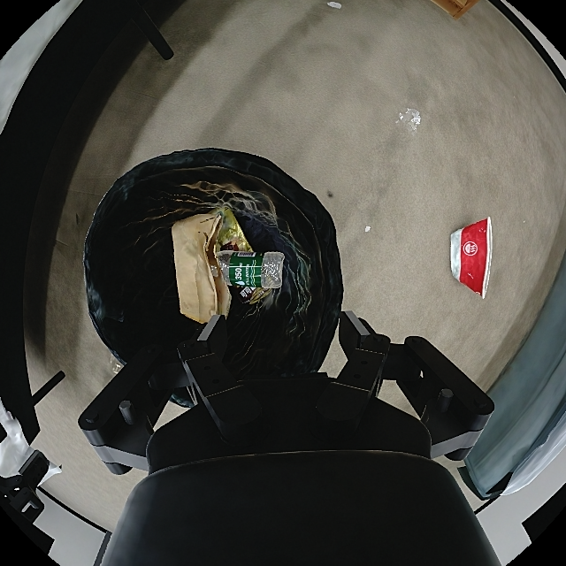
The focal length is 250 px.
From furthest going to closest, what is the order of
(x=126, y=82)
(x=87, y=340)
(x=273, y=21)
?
(x=87, y=340) → (x=126, y=82) → (x=273, y=21)

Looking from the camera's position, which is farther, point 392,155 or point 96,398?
point 392,155

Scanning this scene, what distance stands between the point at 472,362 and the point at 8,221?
1.10 metres

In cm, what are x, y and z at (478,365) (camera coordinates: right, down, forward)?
(60.6, 25.7, 57.4)

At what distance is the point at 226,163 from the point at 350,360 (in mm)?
177

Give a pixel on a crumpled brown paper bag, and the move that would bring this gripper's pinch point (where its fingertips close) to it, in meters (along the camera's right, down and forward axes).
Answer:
(196, 284), offset (-0.127, -0.026, 0.196)

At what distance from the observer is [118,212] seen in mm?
207

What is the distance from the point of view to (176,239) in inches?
12.97

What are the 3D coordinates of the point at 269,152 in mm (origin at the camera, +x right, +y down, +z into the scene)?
(-26, -245, 422)

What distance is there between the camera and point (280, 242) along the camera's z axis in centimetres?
42.0

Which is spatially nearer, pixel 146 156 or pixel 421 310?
pixel 146 156

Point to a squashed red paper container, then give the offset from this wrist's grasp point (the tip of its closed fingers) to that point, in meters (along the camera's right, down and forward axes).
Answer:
[471,263], offset (0.420, -0.072, 0.285)

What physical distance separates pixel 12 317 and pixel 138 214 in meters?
0.37

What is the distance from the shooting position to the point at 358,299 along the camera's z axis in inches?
19.78

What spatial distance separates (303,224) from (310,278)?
0.06 m

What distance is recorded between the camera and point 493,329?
54.3 cm

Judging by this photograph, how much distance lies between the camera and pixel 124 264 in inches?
9.91

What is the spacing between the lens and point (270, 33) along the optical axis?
0.34 meters

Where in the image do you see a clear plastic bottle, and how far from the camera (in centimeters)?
[249,263], 38.6 centimeters

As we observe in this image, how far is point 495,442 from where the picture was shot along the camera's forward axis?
448 mm
